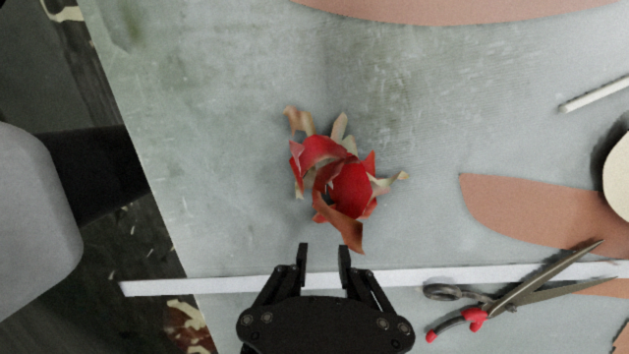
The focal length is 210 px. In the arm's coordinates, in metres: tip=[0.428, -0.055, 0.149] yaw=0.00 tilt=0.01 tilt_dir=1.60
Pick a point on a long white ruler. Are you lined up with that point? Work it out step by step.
Long white ruler: at (447, 277)
Spot straight below the gripper: (322, 214)
Gap right in the picture ≈ 0.162 m
Gap up in the picture ≈ -0.077 m
Picture right, in the arm's axes = (cos(yaw), sin(yaw)) = (cos(0.00), sin(0.00)) = (1.000, 0.000)
Picture up, in the arm's axes = (-sin(yaw), cos(yaw)) = (0.000, 1.000)
Move = gap right × picture right + gap up × picture up = 0.162 × (1.000, 0.000) + (-0.077) × (0.000, 1.000) = (0.162, -0.077) m
Target = tip + move = (0.428, -0.055) + (0.162, -0.077) = (0.590, -0.132) m
Distance to move = √(0.162² + (-0.077)²) = 0.179 m
Lined up (within 0.02 m)? 0.179 ≥ 0.02, so no
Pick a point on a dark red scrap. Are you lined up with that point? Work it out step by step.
Dark red scrap: at (344, 225)
Spot straight below the gripper: (322, 214)
Gap right in the picture ≈ 0.021 m
Gap up in the picture ≈ 0.008 m (as if seen from straight overhead; perspective puts the point's pixel below the landing spot)
Picture right, in the arm's axes = (cos(yaw), sin(yaw)) = (cos(0.00), sin(0.00)) = (1.000, 0.000)
Picture up, in the arm's axes = (-sin(yaw), cos(yaw)) = (0.000, 1.000)
Move = gap right × picture right + gap up × picture up = 0.021 × (1.000, 0.000) + 0.008 × (0.000, 1.000) = (0.021, 0.008) m
Target = tip + move = (0.428, -0.055) + (0.021, 0.008) = (0.449, -0.047) m
Distance to move = √(0.021² + 0.008²) = 0.022 m
Lined up (within 0.02 m)? 0.022 ≥ 0.02, so no
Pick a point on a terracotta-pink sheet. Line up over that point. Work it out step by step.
Terracotta-pink sheet: at (571, 216)
Spot straight below the gripper: (322, 214)
Gap right in the picture ≈ 0.272 m
Gap up in the picture ≈ 0.018 m
Picture right, in the arm's axes = (cos(yaw), sin(yaw)) = (cos(0.00), sin(0.00)) = (1.000, 0.000)
Picture up, in the arm's axes = (-sin(yaw), cos(yaw)) = (0.000, 1.000)
Move = gap right × picture right + gap up × picture up = 0.272 × (1.000, 0.000) + 0.018 × (0.000, 1.000) = (0.272, 0.018) m
Target = tip + move = (0.428, -0.055) + (0.272, 0.018) = (0.700, -0.037) m
Distance to move = √(0.272² + 0.018²) = 0.273 m
Lined up already (within 0.02 m)? 0.273 ≥ 0.02, so no
